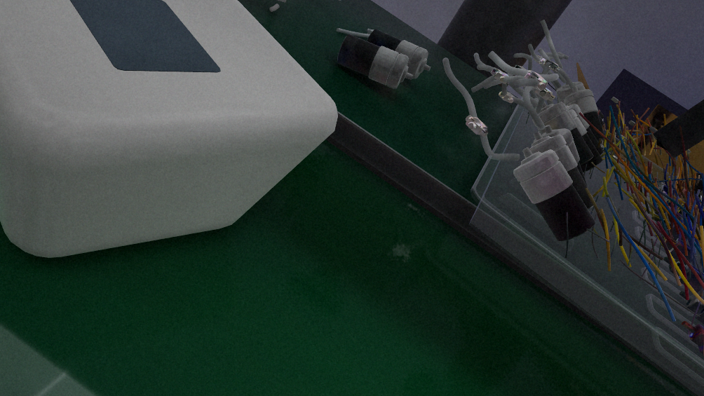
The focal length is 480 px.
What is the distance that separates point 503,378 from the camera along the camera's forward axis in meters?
0.200

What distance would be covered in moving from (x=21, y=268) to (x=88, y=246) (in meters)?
0.017

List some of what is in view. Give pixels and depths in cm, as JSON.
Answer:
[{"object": "clear tray", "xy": [654, 255], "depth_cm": 28.9}, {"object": "cylinder", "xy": [390, 61], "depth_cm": 36.4}]

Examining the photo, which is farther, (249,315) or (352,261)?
(352,261)

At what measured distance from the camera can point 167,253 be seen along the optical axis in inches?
6.49

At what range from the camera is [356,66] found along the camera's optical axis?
1.222ft

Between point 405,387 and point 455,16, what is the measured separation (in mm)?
821

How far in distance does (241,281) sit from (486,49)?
76.2cm

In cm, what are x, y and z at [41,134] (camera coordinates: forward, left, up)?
(10.7, 7.0, 1.4)

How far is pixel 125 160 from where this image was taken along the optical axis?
0.122 metres

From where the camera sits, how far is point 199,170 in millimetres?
144

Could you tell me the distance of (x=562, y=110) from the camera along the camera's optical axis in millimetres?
381

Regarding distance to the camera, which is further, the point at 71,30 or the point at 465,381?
the point at 465,381

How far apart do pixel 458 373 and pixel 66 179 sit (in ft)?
0.500

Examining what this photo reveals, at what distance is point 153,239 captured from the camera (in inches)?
6.35

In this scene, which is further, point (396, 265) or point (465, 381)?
point (396, 265)

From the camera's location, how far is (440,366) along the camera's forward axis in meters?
0.187

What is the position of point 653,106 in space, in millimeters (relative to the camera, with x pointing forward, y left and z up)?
(1262, -797, 242)
